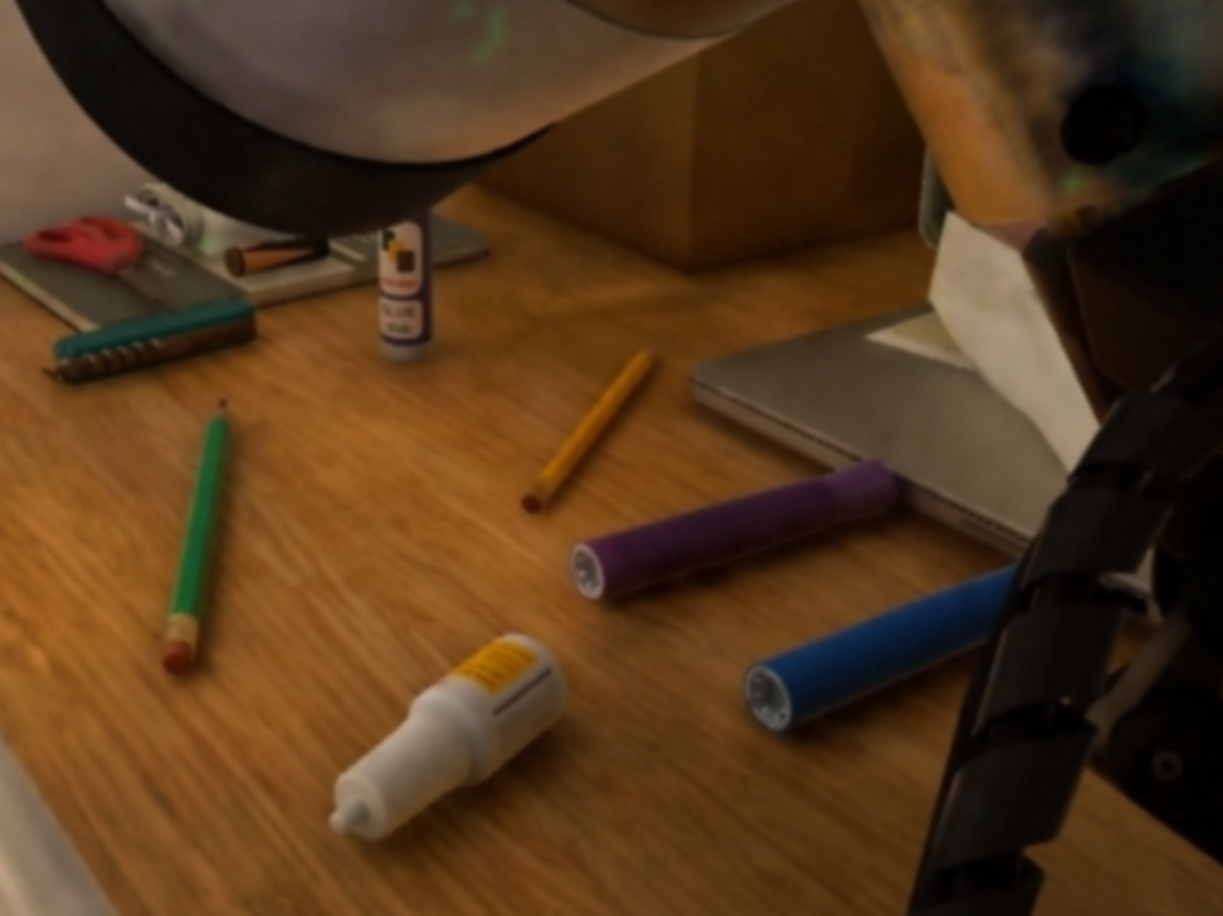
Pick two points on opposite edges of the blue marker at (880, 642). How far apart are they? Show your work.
True span ≈ 1.8 cm
Endpoints: (870, 617), (895, 680)
Apparent span = √((895 - 870)² + (680 - 617)²) = 68 px
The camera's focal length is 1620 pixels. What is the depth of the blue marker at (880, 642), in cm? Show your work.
Depth = focal length · true span / apparent span = 1620 · 1.8 / 68 = 42.9 cm
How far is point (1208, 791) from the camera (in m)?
0.270
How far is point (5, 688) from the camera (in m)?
0.443
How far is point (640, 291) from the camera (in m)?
0.746
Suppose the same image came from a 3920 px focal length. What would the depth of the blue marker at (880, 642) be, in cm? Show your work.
Depth = focal length · true span / apparent span = 3920 · 1.8 / 68 = 103.8 cm
